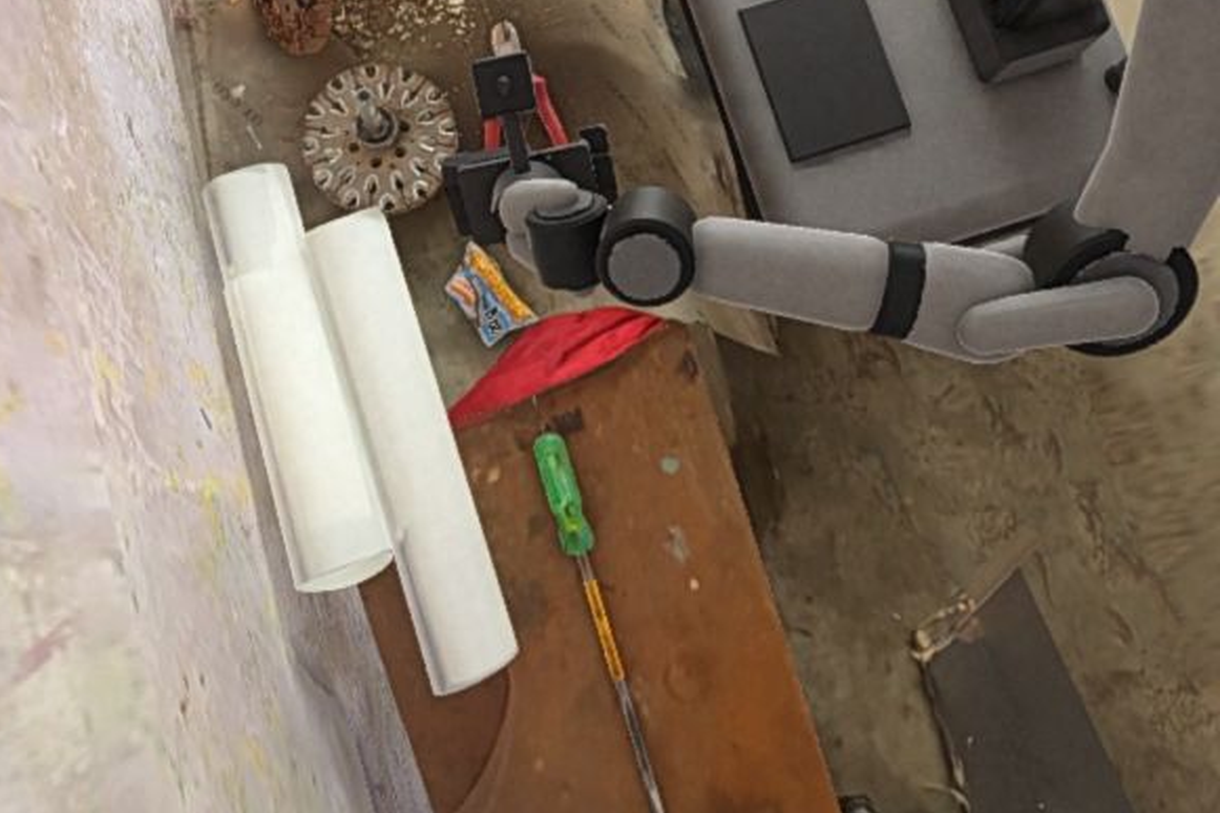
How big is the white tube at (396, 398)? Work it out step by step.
Actual size: about 39.7 cm
Edges: (344, 218), (478, 680)
Size in the image = sqrt((478 - 344)^2 + (680 - 218)^2) = 481 px
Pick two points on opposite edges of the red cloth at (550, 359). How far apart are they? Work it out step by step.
Actual size: about 6.1 cm
Edges: (534, 323), (562, 384)
Size in the image = sqrt((562 - 534)^2 + (384 - 323)^2) = 67 px
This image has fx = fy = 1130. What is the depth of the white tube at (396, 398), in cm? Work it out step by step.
Depth = focal length * actual size / size in the image = 1130 * 39.7 / 481 = 93.3 cm
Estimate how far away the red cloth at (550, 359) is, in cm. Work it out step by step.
Depth = focal length * actual size / size in the image = 1130 * 6.1 / 67 = 102.9 cm
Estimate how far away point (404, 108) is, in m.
1.001
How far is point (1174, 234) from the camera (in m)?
0.647
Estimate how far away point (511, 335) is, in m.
1.016
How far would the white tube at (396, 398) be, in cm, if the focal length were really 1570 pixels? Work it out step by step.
Depth = focal length * actual size / size in the image = 1570 * 39.7 / 481 = 129.6 cm
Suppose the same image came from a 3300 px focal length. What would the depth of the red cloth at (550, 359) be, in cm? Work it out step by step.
Depth = focal length * actual size / size in the image = 3300 * 6.1 / 67 = 300.4 cm
